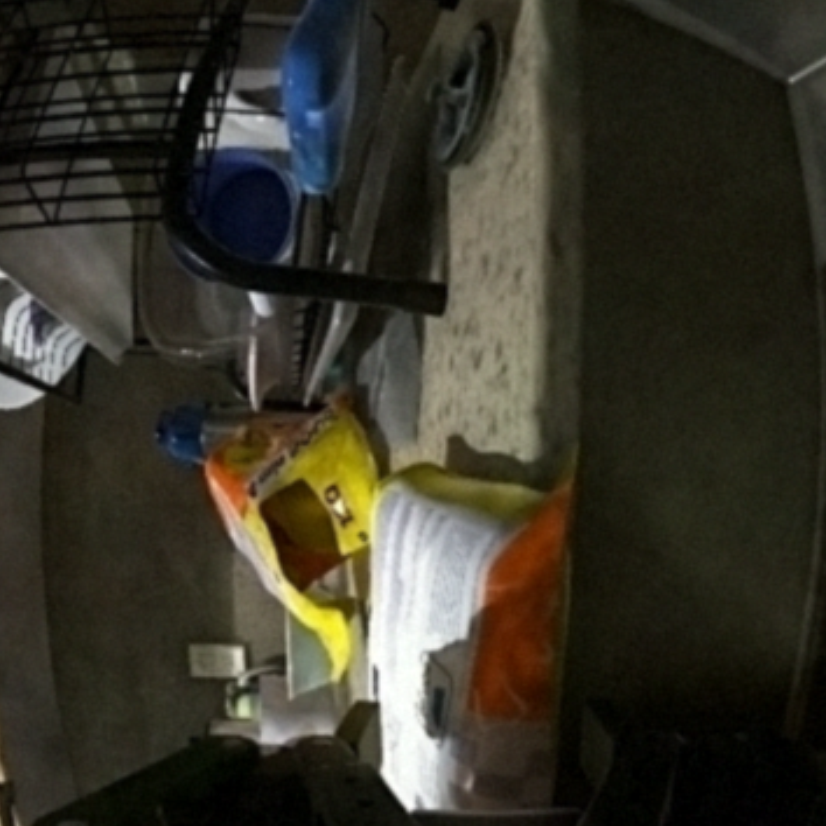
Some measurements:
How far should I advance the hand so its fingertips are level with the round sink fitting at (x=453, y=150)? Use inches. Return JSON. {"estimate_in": 1.9}
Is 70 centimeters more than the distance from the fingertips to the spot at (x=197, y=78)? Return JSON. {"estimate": true}
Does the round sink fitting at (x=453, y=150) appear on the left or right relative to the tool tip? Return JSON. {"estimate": "left"}
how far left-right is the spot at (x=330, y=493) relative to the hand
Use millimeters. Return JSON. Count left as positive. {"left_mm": 99}
